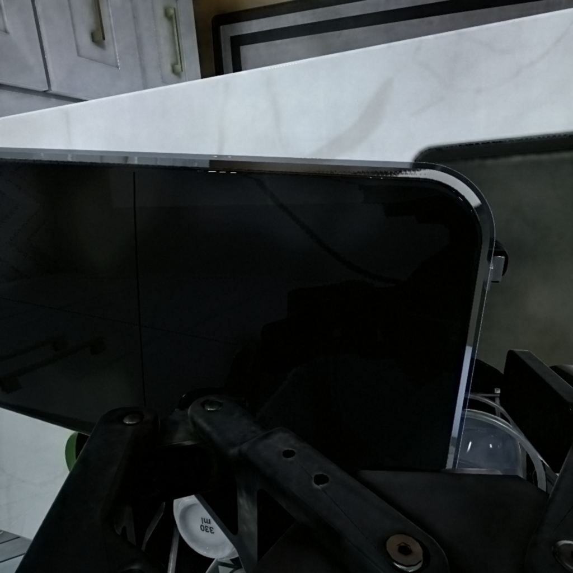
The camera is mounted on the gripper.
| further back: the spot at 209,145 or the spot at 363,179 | The spot at 209,145. |
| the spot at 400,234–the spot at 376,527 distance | 9 centimeters. |
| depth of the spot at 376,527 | 7 centimeters. |
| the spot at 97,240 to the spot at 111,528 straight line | 13 centimeters. |
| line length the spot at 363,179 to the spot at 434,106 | 26 centimeters. |
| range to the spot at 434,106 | 35 centimeters. |
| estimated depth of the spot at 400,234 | 13 centimeters. |
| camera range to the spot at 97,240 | 18 centimeters. |
